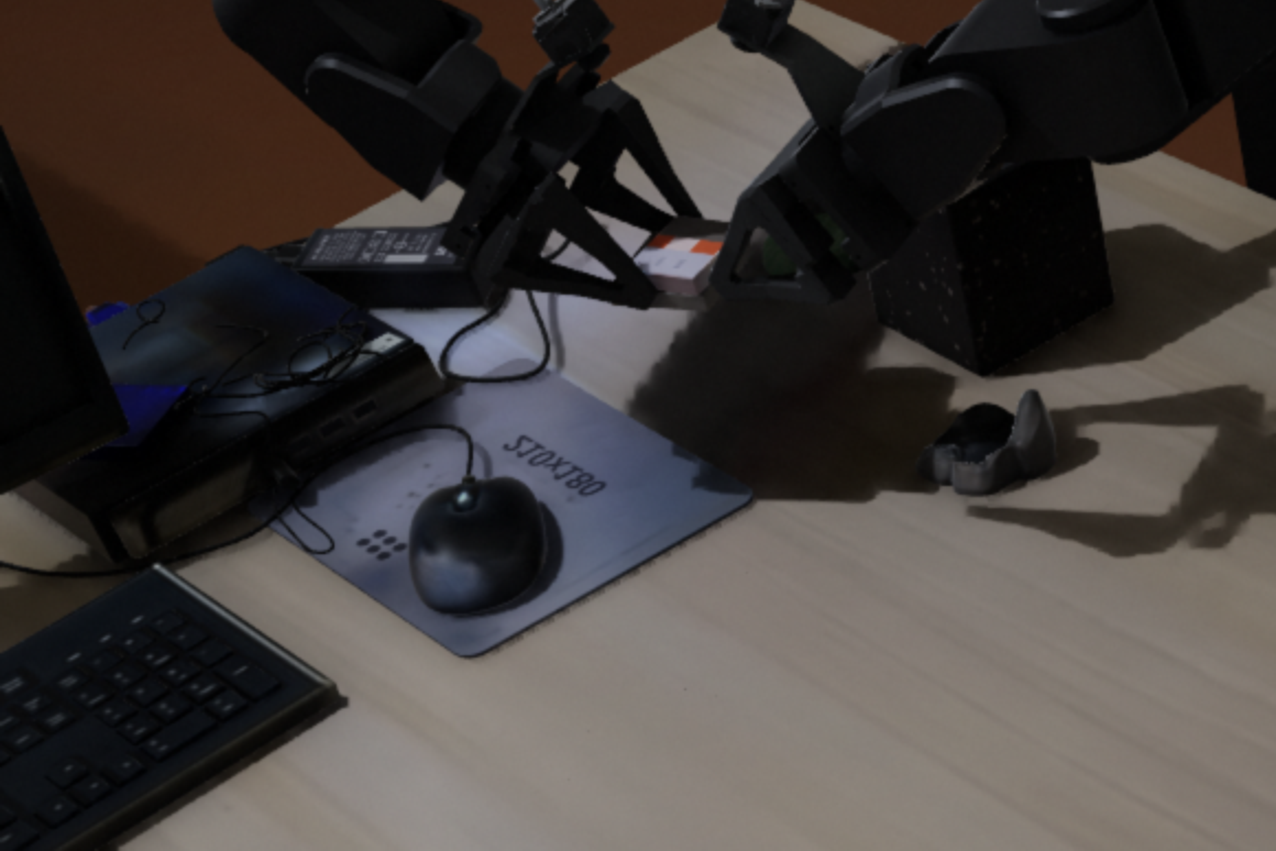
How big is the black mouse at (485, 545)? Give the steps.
True span ~ 6.8 cm
Edges: (407, 545), (545, 545)
Span in the image = 545 - 407 = 138 px
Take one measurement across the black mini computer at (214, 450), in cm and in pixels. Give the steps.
True span ~ 20.6 cm
Edges: (66, 529), (419, 343)
Span in the image = sqrt((419 - 66)**2 + (529 - 343)**2) = 399 px
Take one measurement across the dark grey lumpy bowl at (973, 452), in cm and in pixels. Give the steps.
True span ~ 7.2 cm
Edges: (917, 472), (1053, 425)
Span in the image = sqrt((1053 - 917)**2 + (472 - 425)**2) = 144 px
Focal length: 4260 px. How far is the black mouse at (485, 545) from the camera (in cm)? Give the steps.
Depth = focal length * true span / span in the image = 4260 * 6.8 / 138 = 209.9 cm
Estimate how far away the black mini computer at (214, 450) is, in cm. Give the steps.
Depth = focal length * true span / span in the image = 4260 * 20.6 / 399 = 219.9 cm
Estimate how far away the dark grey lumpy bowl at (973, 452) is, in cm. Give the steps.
Depth = focal length * true span / span in the image = 4260 * 7.2 / 144 = 213.0 cm
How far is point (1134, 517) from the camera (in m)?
2.03
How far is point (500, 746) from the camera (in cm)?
197.0
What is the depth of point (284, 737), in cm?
200.8
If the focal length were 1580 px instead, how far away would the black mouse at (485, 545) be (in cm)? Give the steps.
Depth = focal length * true span / span in the image = 1580 * 6.8 / 138 = 77.9 cm
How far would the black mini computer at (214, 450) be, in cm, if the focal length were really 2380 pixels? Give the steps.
Depth = focal length * true span / span in the image = 2380 * 20.6 / 399 = 122.9 cm
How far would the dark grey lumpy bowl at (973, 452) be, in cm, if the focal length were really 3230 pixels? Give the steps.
Depth = focal length * true span / span in the image = 3230 * 7.2 / 144 = 161.5 cm
